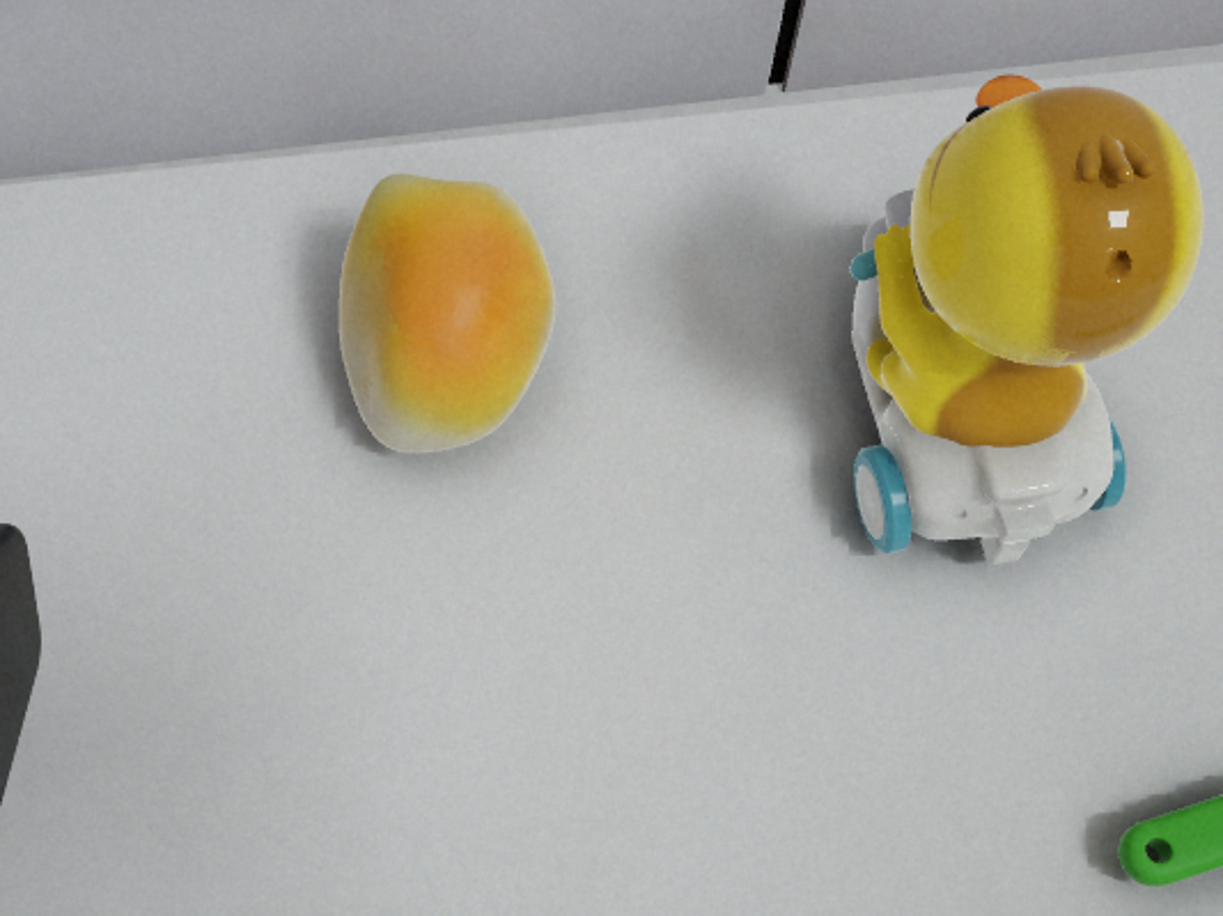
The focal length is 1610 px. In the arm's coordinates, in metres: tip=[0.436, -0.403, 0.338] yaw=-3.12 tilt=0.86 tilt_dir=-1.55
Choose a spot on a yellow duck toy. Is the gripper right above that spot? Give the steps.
Yellow duck toy: at (955, 281)
Going straight down, the gripper lands: below the picture
Error right in the picture ~ 0.070 m
Error up in the picture ~ 0.120 m
Picture right, in the arm's axes = (cos(yaw), sin(yaw)) = (cos(-3.12), sin(-3.12)) = (-1.000, -0.022)
Picture up, in the arm's axes = (-sin(yaw), cos(yaw)) = (0.022, -1.000)
Move = error right * picture right + error up * picture up = 0.070 * (-1.000, -0.022) + 0.120 * (0.022, -1.000) = (-0.067, -0.122) m
New position = tip + move = (0.436, -0.403) + (-0.067, -0.122) = (0.369, -0.525) m
Distance to move = sqrt((-0.067)**2 + (-0.122)**2) = 0.139 m
Lined up (within 0.02 m)? 0.139 >= 0.02, so no
